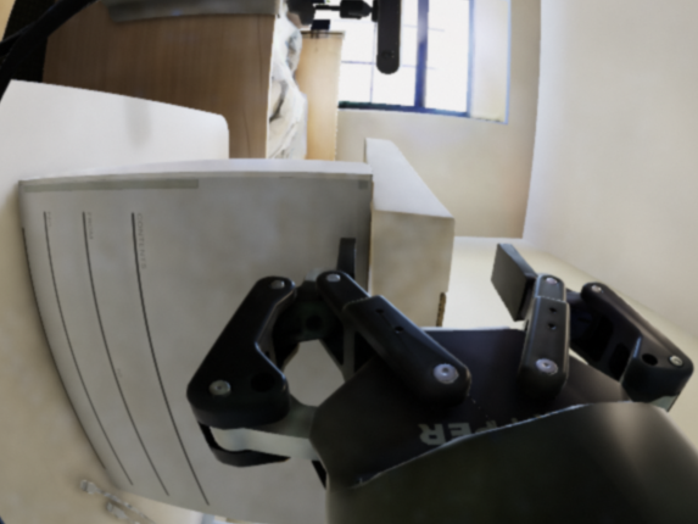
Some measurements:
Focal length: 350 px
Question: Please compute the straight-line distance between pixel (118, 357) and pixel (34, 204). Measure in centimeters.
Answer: Best guess: 12.6 centimeters.

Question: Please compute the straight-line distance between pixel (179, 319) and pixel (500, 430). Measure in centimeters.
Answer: Best guess: 20.6 centimeters.

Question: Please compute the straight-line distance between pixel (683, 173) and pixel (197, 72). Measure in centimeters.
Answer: Best guess: 210.2 centimeters.

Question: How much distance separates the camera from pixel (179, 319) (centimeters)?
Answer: 20.2 centimeters, roughly.

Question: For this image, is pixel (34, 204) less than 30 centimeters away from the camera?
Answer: Yes.

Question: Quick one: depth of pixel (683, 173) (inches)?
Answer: The depth is 46.3 inches.

